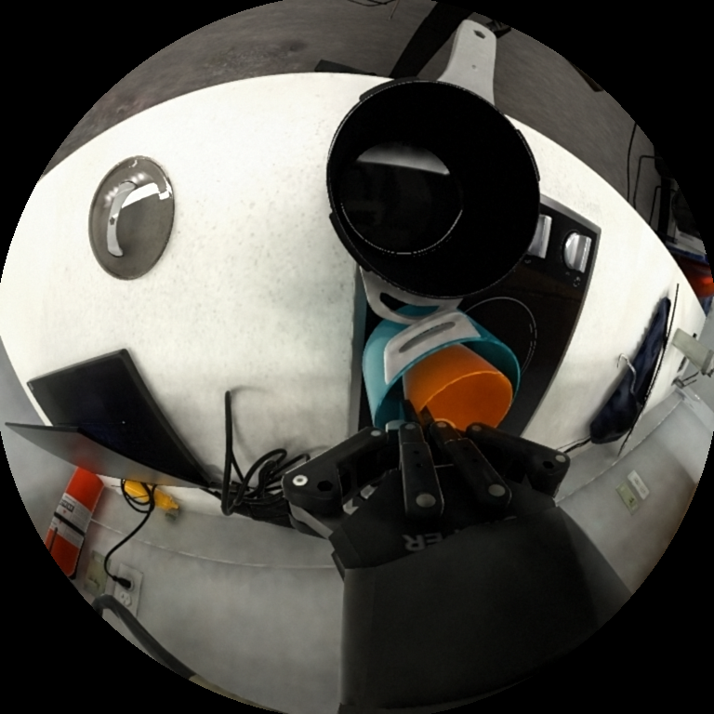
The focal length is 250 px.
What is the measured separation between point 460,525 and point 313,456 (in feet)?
0.87

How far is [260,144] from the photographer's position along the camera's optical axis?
0.13 metres

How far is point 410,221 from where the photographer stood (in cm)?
16.6

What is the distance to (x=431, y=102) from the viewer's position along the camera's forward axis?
80mm

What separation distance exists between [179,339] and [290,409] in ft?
0.44

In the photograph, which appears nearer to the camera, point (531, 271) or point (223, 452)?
point (531, 271)

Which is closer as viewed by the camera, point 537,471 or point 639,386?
point 537,471

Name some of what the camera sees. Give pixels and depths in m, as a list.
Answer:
- stove knob (577,252): 0.178 m
- black pot (451,237): 0.172 m

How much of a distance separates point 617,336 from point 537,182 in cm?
42.6

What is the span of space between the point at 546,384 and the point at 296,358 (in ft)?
1.11

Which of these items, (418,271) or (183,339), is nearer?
(418,271)

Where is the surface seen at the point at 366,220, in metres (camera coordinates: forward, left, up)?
(0.163, -0.007, 0.098)

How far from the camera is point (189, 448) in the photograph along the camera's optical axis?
0.27m

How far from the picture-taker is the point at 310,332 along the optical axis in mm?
212

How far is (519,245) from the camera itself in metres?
0.11

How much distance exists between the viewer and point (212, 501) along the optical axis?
35.4cm

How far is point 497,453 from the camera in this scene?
11.1cm

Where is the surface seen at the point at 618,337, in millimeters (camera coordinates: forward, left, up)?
(280, -481, 37)
